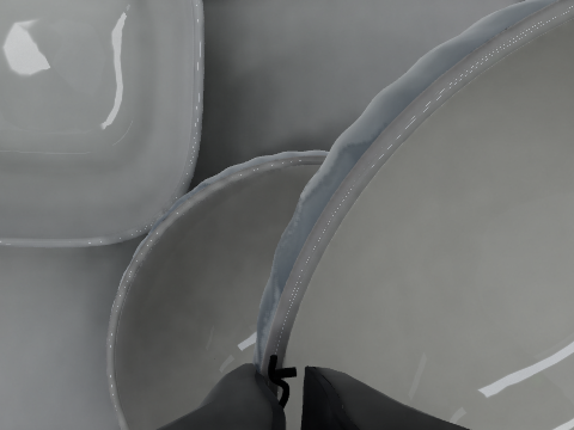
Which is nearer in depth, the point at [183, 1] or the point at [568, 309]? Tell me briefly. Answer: That's the point at [568, 309].
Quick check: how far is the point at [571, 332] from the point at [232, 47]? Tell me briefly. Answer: 5.8 inches or so.
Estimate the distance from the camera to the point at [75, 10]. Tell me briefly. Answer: Somewhere near 9.1 inches.
